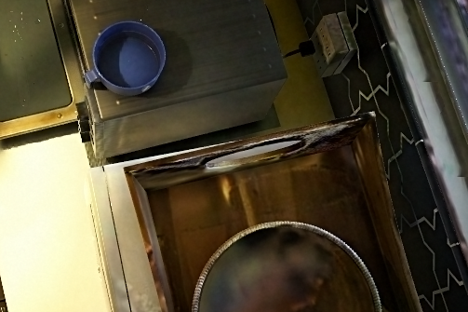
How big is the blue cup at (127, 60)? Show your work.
Actual size ≈ 11.0 cm
Edge pixels: (116, 92), (140, 23)
Size in pixels = √((140 − 116)² + (92 − 23)²) = 73 px
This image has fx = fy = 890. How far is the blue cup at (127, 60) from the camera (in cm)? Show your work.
Depth = focal length × actual size ÷ size in pixels = 890 × 11.0 ÷ 73 = 134.1 cm
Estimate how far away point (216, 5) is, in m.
1.400
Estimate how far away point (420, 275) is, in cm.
140.8
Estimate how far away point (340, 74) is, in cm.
155.0
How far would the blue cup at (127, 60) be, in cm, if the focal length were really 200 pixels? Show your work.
Depth = focal length × actual size ÷ size in pixels = 200 × 11.0 ÷ 73 = 30.1 cm
